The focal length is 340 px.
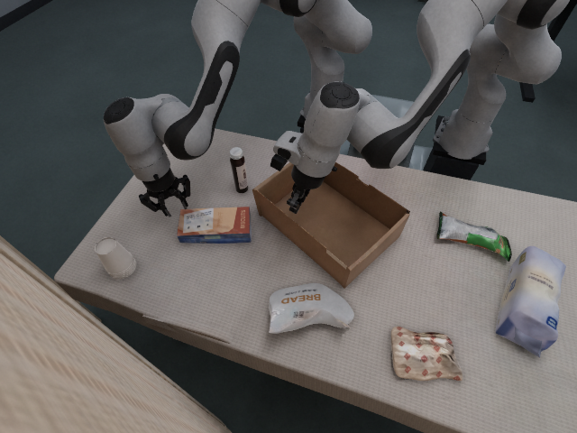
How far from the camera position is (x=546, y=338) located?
2.473 ft

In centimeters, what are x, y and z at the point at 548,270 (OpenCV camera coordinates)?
(62.1, 12.8, 82.3)

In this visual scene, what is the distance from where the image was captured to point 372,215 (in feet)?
3.414

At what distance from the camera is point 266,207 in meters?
0.987

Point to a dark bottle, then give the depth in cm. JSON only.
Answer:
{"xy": [237, 165], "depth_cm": 100.5}

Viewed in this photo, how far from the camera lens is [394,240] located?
0.981 meters

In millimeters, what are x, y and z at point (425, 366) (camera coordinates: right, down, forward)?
(306, 334, 766)

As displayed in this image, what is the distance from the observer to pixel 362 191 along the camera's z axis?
1013 millimetres

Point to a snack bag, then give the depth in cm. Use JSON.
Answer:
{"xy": [490, 242], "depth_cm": 94.3}

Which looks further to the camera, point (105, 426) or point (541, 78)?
point (541, 78)

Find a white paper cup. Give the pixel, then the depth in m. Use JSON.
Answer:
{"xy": [116, 265], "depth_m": 0.883}

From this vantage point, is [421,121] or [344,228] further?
[344,228]

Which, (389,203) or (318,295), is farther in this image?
(389,203)

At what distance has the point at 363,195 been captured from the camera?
1.019 meters

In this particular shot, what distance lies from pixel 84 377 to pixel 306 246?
0.756 metres

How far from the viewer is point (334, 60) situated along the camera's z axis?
3.655 ft

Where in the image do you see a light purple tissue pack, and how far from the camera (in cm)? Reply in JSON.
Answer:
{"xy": [527, 290], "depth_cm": 79.0}

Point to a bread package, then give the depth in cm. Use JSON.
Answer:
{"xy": [328, 307], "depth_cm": 83.1}

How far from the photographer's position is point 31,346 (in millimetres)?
168

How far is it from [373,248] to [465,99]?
0.602 m

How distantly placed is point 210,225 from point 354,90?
0.556 metres

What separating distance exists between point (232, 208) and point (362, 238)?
15.38 inches
